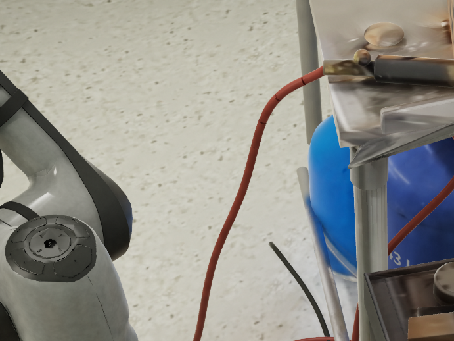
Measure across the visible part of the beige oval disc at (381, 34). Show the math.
Physical span ≈ 5.9 cm
Edges: (363, 34), (404, 34)
Span in pixels = 404 - 363 = 41 px
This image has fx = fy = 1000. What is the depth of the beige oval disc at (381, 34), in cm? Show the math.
Depth = focal length × physical span / span in pixels = 1000 × 5.9 / 41 = 143.9 cm
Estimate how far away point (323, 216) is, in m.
2.25
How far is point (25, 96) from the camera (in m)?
0.88
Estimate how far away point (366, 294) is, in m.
1.23
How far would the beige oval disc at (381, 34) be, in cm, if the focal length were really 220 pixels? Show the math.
Depth = focal length × physical span / span in pixels = 220 × 5.9 / 41 = 31.7 cm
